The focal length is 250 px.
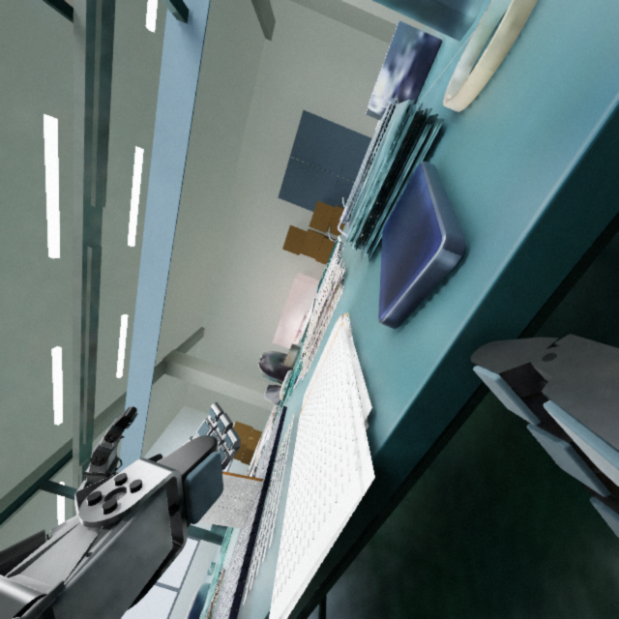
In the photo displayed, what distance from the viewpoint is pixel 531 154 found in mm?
117

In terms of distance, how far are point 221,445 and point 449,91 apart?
60.5 cm

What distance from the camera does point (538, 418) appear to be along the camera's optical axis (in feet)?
0.290

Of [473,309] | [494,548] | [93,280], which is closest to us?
[473,309]

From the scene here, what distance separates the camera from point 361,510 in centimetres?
17.6

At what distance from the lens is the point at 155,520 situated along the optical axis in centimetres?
8.8

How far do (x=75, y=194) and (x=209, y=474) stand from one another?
131.4cm

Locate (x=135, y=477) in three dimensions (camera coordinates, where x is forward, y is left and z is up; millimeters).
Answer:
(91, 64, -62)

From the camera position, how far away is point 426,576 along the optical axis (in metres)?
0.948

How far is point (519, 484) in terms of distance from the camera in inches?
29.67

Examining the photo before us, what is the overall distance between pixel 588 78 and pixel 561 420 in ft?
0.449

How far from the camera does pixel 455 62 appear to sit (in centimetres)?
31.2

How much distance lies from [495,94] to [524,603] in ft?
3.641

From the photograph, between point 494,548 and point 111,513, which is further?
point 494,548

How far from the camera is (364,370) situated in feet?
0.752

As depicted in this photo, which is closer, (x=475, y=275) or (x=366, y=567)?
(x=475, y=275)

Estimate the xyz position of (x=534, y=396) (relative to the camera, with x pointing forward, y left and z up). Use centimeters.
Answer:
(8.8, -7.9, -3.1)
